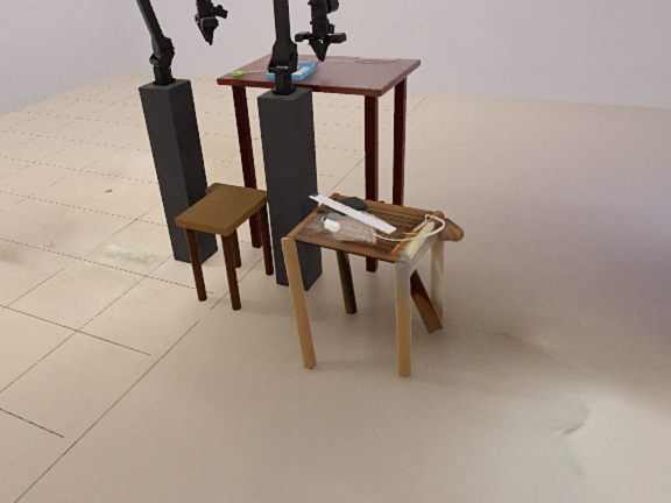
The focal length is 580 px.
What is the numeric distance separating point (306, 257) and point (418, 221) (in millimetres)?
529

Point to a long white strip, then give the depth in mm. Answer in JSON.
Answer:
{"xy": [324, 199], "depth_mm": 1980}

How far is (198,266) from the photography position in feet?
7.155

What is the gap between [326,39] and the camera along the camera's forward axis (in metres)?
2.084

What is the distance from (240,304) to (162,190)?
594mm

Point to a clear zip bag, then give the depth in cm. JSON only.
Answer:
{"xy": [346, 224], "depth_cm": 187.7}

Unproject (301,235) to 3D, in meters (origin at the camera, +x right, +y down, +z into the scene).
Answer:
(-0.108, -0.050, 1.832)

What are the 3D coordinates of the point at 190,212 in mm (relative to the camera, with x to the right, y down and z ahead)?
(-534, -144, 2114)

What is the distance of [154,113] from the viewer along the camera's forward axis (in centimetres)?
217.1

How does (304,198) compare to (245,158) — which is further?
(245,158)

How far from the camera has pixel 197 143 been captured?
231.2 cm

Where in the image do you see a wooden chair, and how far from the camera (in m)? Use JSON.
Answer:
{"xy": [311, 231], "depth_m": 1.855}

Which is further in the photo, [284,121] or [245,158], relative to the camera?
[245,158]

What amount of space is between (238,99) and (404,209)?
2.668 ft

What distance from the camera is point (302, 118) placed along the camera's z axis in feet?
6.507

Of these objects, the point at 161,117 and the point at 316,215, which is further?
the point at 161,117

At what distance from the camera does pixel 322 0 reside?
2.033 meters

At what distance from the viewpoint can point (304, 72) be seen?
212.5 centimetres

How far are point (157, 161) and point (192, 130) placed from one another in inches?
7.37

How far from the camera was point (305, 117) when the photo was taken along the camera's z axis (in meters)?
2.006
